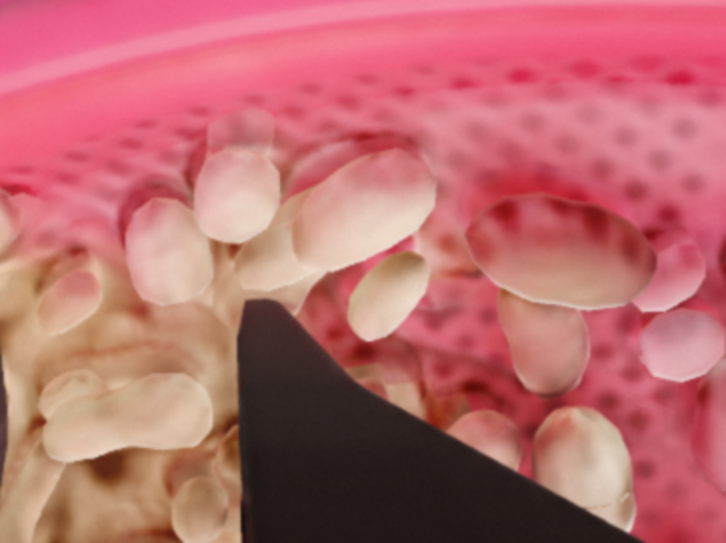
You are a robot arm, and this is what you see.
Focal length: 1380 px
Guess how far the point at [236, 157] is from the lens. Answer in a sentence. Measured from the camera, the point at [236, 157] is 200 mm away.
Guess how far the point at [73, 13] is from the lens. Answer in a sentence. Measured from the camera, the point at [73, 13] is 153 mm away.
My fingers vs the point at [236, 157]: how far apart, left to right? Answer in a sentence. In the left-right direction, the point at [236, 157] is displaced from the claw by 7 mm right.
